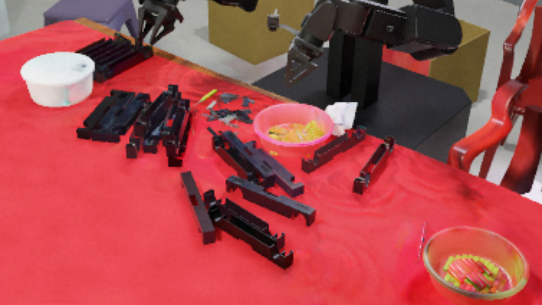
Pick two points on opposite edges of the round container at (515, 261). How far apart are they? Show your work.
Physical size ≈ 16.9 cm
Edge pixels: (427, 267), (528, 267)
Apparent size = 528 − 427 = 101 px
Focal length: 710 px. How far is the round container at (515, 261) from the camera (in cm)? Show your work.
Depth = focal length × physical size / apparent size = 710 × 16.9 / 101 = 118.8 cm
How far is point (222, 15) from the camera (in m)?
3.031
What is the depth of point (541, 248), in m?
1.288
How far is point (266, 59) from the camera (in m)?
3.038
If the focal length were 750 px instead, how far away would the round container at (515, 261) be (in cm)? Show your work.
Depth = focal length × physical size / apparent size = 750 × 16.9 / 101 = 125.5 cm
